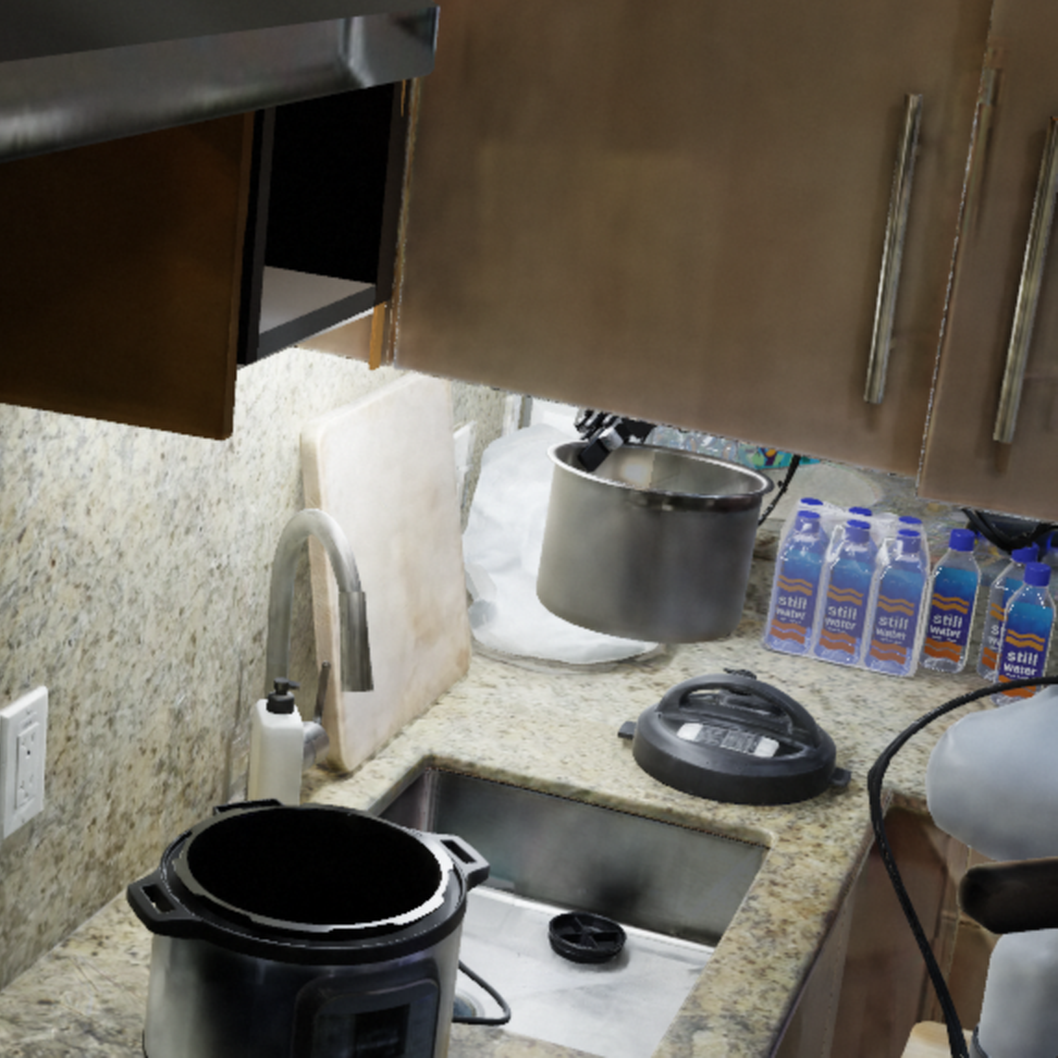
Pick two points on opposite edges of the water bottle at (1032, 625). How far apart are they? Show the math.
Physical size ≈ 5.6 cm
Endpoints: (1004, 621), (1052, 628)
Apparent size = sqrt((1052 - 1004)^2 + (628 - 621)^2) = 49 px
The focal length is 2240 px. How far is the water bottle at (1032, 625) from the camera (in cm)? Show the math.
Distance from the camera = focal length * physical size / apparent size = 2240 * 5.6 / 49 = 256.0 cm
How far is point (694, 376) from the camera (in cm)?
156.7
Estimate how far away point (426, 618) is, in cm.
255.5
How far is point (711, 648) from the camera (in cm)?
286.0
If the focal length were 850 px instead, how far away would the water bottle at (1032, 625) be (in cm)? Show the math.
Distance from the camera = focal length * physical size / apparent size = 850 * 5.6 / 49 = 97.1 cm
